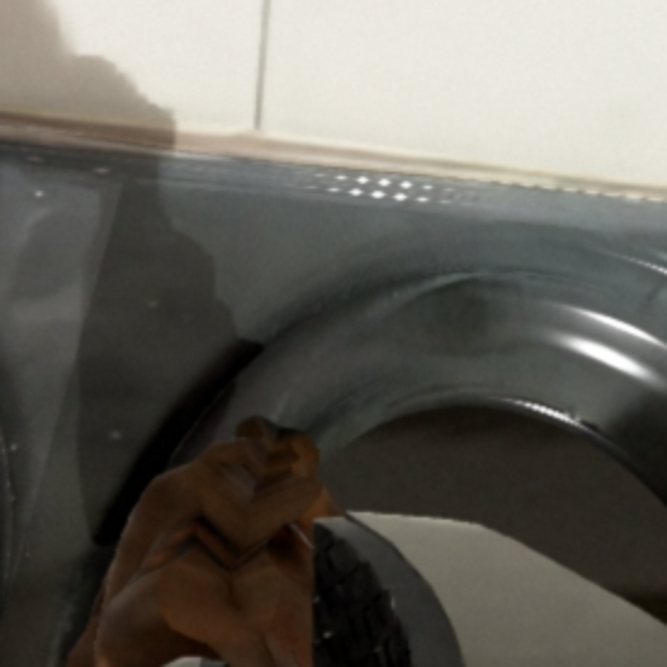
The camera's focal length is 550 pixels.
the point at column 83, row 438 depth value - 251 millimeters
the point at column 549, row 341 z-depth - 403 millimeters
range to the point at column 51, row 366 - 260 millimeters
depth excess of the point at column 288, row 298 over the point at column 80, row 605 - 61 millimeters
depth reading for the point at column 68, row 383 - 258 millimeters
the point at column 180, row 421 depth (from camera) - 269 millimeters
